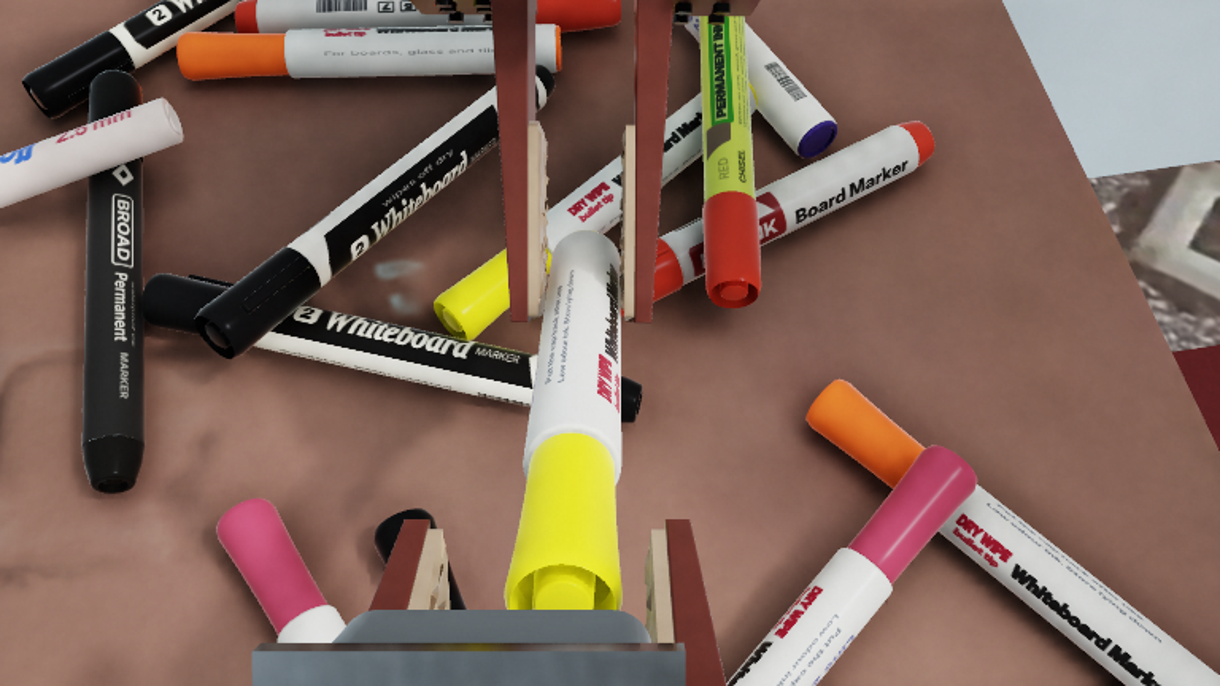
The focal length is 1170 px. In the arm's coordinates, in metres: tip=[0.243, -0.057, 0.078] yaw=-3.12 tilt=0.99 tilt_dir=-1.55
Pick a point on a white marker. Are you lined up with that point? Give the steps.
White marker: at (828, 610)
Going straight down, the gripper lands at: (550, 603)
Error right in the image ~ 0.060 m
Error up in the image ~ 0.035 m
Image right, in the arm's axes = (cos(yaw), sin(yaw)) = (cos(-3.12), sin(-3.12)) = (-1.000, -0.022)
Image up, in the arm's axes = (-sin(yaw), cos(yaw)) = (0.022, -1.000)
Move = error right * image right + error up * image up = 0.060 * (-1.000, -0.022) + 0.035 * (0.022, -1.000) = (-0.059, -0.036) m
Target = tip + move = (0.243, -0.057) + (-0.059, -0.036) = (0.184, -0.093) m
Length of the move = sqrt((-0.059)**2 + (-0.036)**2) = 0.069 m
Lined up (within 0.02 m)? 0.069 >= 0.02, so no
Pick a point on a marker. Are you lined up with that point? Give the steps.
Marker: at (1023, 551)
Going straight down, the gripper lands at: (550, 603)
Error right in the image ~ 0.113 m
Error up in the image ~ 0.054 m
Image right, in the arm's axes = (cos(yaw), sin(yaw)) = (cos(-3.12), sin(-3.12)) = (-1.000, -0.022)
Image up, in the arm's axes = (-sin(yaw), cos(yaw)) = (0.022, -1.000)
Move = error right * image right + error up * image up = 0.113 * (-1.000, -0.022) + 0.054 * (0.022, -1.000) = (-0.112, -0.056) m
Target = tip + move = (0.243, -0.057) + (-0.112, -0.056) = (0.131, -0.113) m
Length of the move = sqrt((-0.112)**2 + (-0.056)**2) = 0.125 m
Lined up (within 0.02 m)? 0.125 >= 0.02, so no
